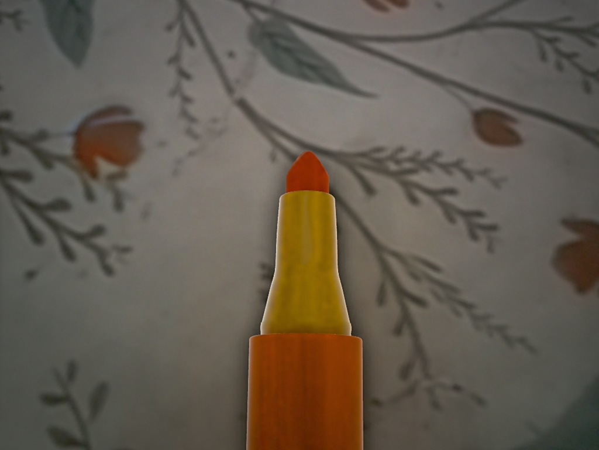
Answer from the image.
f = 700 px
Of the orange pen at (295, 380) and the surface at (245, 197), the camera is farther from the surface at (245, 197).
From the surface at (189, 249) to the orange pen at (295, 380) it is 33 millimetres.
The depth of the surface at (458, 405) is 103 millimetres.
